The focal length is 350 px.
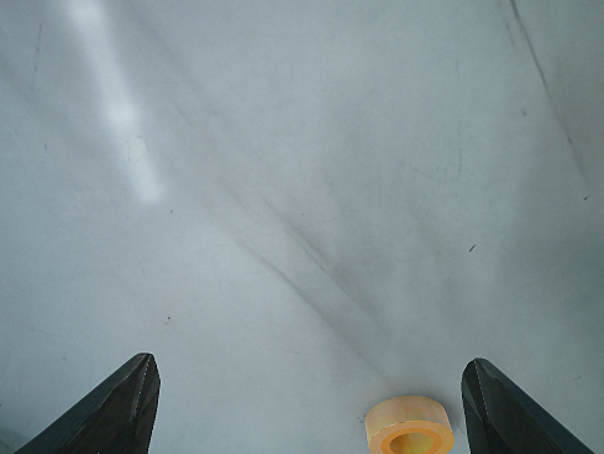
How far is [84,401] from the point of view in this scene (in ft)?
0.251

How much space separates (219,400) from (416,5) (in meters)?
0.224

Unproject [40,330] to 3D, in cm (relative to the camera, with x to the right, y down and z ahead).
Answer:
(-14.0, 5.5, 18.8)

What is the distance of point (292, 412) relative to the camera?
0.740ft

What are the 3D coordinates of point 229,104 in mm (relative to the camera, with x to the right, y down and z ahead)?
(-26, -44, 127)

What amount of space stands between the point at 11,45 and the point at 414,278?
7.07 inches

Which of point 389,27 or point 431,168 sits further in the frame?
point 431,168

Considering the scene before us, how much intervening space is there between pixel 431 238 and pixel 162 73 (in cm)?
12.5

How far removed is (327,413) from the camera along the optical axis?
226mm

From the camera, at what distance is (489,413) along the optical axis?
0.085m

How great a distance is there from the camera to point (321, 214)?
0.151 meters

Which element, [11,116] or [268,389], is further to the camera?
[268,389]

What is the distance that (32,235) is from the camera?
0.513ft

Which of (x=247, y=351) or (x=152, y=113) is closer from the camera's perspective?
(x=152, y=113)

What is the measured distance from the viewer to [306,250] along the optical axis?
0.160 m

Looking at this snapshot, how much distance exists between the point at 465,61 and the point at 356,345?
0.468 feet

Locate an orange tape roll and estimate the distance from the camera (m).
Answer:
[414, 421], 0.202 m

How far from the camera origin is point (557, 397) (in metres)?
0.217
